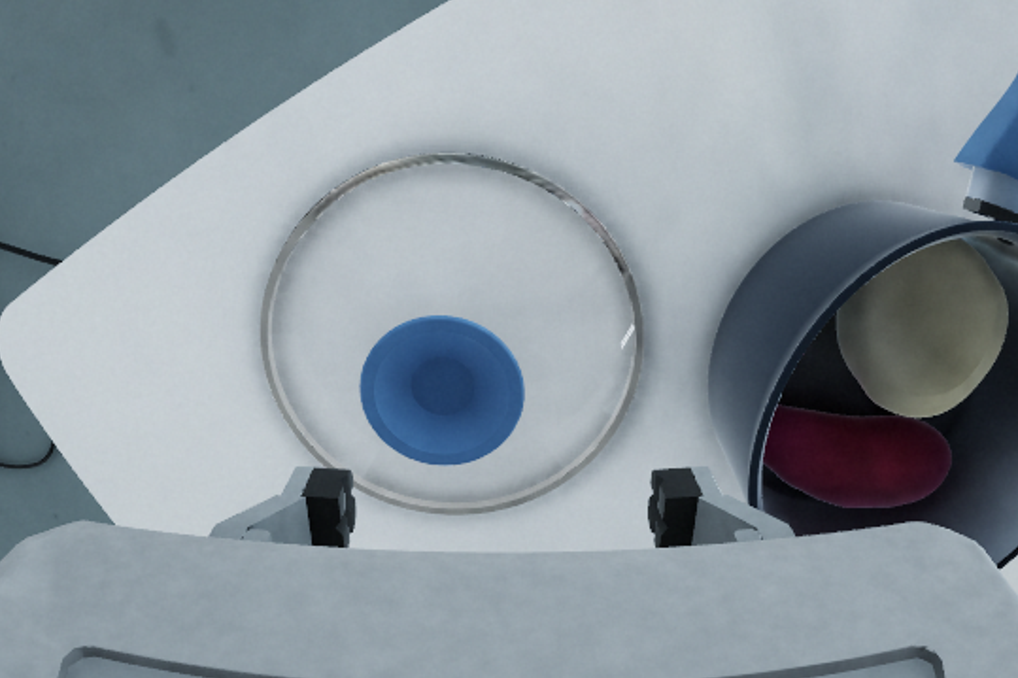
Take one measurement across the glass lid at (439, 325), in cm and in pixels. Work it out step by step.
True span ≈ 16.6 cm
Endpoints: (294, 228), (611, 440)
Span in pixels = √((611 - 294)² + (440 - 228)²) = 381 px
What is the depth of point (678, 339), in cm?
32.0
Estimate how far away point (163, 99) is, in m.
1.02
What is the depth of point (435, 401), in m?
0.28
